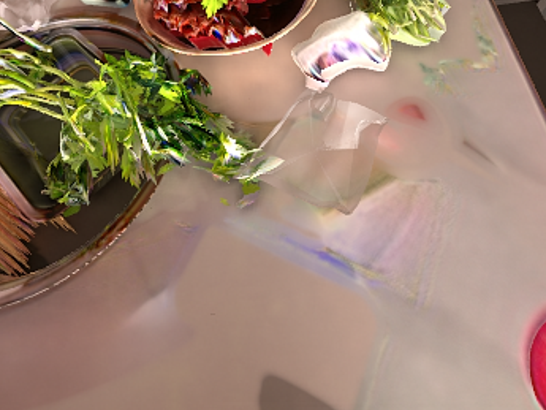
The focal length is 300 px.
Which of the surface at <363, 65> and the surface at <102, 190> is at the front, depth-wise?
surface at <363, 65>
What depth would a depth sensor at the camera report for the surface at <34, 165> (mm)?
443
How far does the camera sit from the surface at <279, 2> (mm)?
324
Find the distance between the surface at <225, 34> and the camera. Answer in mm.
308
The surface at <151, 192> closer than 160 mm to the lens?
no
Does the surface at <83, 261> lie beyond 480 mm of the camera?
no
